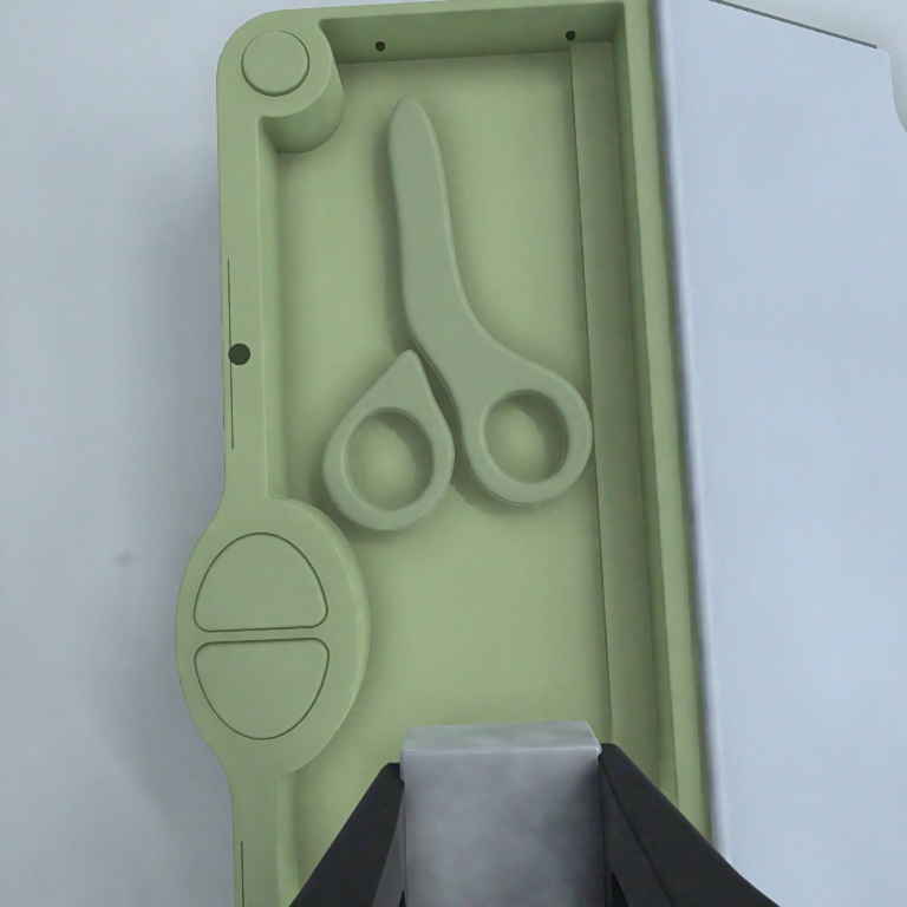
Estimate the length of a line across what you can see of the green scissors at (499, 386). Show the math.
True size: about 7.3 cm
Edges: (393, 191), (558, 494)
Size in the image = sqrt((558 - 393)^2 + (494 - 191)^2) = 345 px
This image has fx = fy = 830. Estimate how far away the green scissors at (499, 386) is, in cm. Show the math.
Depth = focal length * true size / size in the image = 830 * 7.3 / 345 = 17.6 cm
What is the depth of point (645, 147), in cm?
16.5
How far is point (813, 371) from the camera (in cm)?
17.5
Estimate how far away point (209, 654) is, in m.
0.157
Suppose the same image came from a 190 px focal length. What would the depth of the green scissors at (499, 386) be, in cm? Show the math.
Depth = focal length * true size / size in the image = 190 * 7.3 / 345 = 4.0 cm
